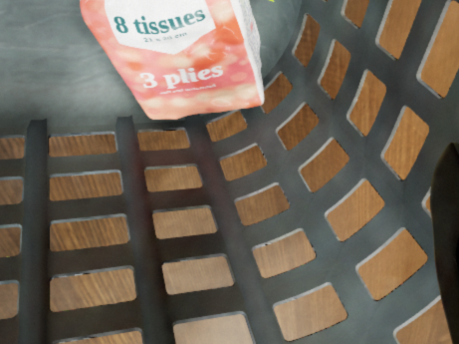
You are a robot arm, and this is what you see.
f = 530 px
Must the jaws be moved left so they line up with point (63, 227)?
Yep.
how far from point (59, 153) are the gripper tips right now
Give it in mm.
207 millimetres.
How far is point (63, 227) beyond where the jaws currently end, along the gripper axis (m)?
0.154 metres.
